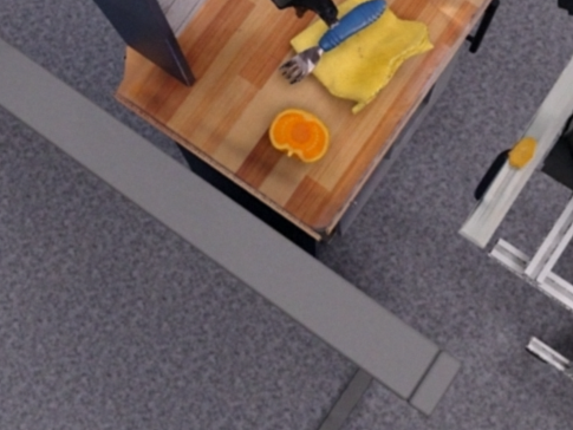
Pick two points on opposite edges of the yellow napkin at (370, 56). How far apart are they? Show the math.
Actual span ≈ 11.2 cm
Opposite edges: (329, 92), (412, 21)
Apparent span = sqrt((412 - 329)^2 + (92 - 21)^2) = 109 px
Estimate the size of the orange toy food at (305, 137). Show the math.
Actual span ≈ 6.1 cm
Opposite edges: (273, 121), (327, 148)
Apparent span = sqrt((327 - 273)^2 + (148 - 121)^2) = 60 px
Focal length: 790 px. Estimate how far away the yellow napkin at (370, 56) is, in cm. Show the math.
Depth = focal length * actual span / apparent span = 790 * 11.2 / 109 = 81.2 cm
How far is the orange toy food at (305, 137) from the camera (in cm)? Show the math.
Depth = focal length * actual span / apparent span = 790 * 6.1 / 60 = 80.3 cm
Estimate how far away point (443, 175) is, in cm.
139.7
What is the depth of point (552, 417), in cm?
129.2
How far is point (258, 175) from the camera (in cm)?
80.9
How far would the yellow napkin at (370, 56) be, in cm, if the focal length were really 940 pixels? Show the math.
Depth = focal length * actual span / apparent span = 940 * 11.2 / 109 = 96.6 cm
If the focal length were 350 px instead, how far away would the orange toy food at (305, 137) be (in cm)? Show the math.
Depth = focal length * actual span / apparent span = 350 * 6.1 / 60 = 35.6 cm
